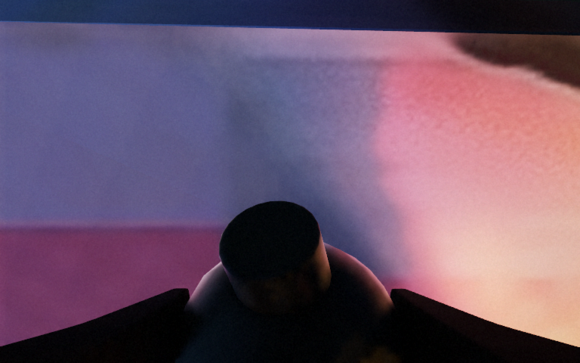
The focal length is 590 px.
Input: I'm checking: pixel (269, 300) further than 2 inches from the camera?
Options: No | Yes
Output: Yes
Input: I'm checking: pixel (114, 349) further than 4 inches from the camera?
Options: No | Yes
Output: No
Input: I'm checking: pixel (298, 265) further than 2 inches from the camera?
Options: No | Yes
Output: Yes
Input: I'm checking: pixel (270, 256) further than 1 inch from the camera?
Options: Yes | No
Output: Yes
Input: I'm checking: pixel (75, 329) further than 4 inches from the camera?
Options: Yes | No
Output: No
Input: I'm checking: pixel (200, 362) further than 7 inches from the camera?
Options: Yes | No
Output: No
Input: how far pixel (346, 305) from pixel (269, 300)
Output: 0.5 inches
